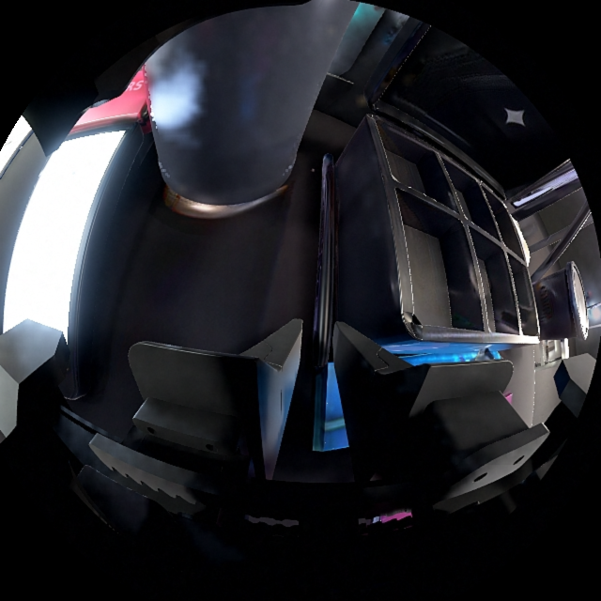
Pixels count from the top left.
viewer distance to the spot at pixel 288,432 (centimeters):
11.2
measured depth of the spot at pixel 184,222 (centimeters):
12.5
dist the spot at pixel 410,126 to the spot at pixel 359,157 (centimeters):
6.1
